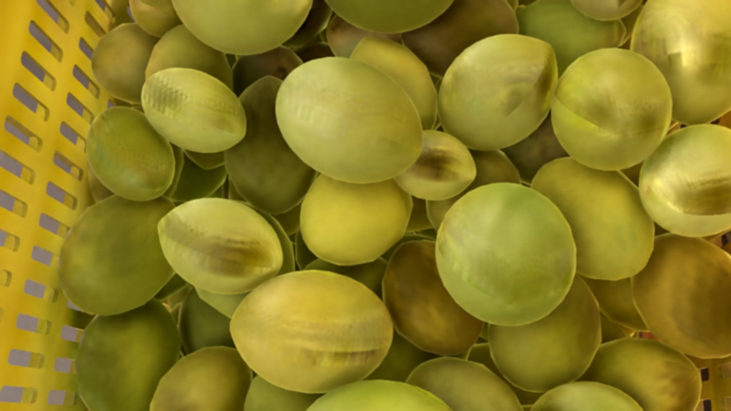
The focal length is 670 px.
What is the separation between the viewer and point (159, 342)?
0.329 metres

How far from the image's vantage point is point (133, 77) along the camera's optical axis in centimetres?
34.0

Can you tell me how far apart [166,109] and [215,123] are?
0.022 m

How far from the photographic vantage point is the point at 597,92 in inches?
10.18

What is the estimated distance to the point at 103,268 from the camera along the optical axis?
0.295 meters

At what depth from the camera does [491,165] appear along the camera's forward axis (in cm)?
31.0

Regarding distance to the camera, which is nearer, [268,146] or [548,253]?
[548,253]

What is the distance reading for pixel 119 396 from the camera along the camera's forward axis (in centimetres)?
31.4

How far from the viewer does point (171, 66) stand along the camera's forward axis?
0.312 meters

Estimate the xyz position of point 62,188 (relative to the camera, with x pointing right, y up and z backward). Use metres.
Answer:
(-0.148, 0.009, -0.329)

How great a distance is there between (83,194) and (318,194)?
13.6 cm

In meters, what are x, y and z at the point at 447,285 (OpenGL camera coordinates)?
(0.032, -0.031, -0.260)

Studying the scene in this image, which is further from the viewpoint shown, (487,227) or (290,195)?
(290,195)

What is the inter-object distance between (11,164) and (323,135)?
392 millimetres

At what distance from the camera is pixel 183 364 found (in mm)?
311

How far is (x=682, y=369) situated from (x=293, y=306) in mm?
170

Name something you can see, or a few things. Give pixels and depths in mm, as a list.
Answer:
- lemon (126, 153): 284 mm

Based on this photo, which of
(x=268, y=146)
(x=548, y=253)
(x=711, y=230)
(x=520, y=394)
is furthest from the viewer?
(x=520, y=394)
